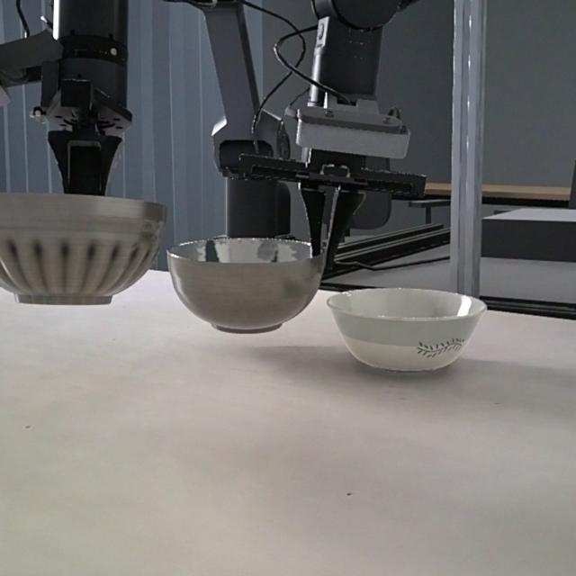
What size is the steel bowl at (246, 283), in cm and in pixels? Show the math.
True size ~ 12.5 cm
Edges: (173, 285), (319, 285)
Size in pixels = 319 - 173 = 146 px
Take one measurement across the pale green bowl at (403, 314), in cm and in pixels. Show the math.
True size ~ 10.8 cm
Edges: (338, 330), (474, 330)
Size in pixels = 474 - 338 = 136 px
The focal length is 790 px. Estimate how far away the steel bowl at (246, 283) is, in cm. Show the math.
Depth = focal length * true size / size in pixels = 790 * 12.5 / 146 = 67.6 cm
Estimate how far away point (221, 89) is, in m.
1.011
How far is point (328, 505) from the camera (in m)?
0.402
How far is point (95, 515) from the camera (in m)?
0.389
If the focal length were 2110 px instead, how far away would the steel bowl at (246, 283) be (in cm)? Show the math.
Depth = focal length * true size / size in pixels = 2110 * 12.5 / 146 = 180.7 cm
